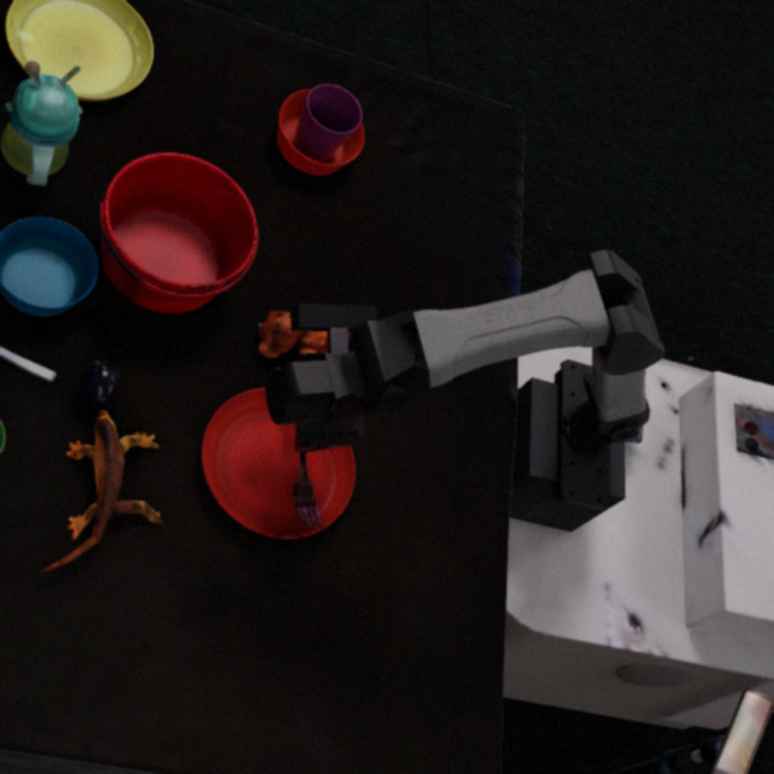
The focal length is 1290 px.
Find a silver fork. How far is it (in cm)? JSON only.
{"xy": [305, 491], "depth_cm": 147.0}
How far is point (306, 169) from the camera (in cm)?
166.8
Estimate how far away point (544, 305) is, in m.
1.241
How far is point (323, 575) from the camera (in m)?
1.460
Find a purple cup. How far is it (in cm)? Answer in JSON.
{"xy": [322, 139], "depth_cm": 163.7}
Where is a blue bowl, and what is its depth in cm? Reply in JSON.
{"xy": [52, 269], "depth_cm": 148.2}
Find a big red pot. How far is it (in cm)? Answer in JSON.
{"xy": [149, 218], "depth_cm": 156.0}
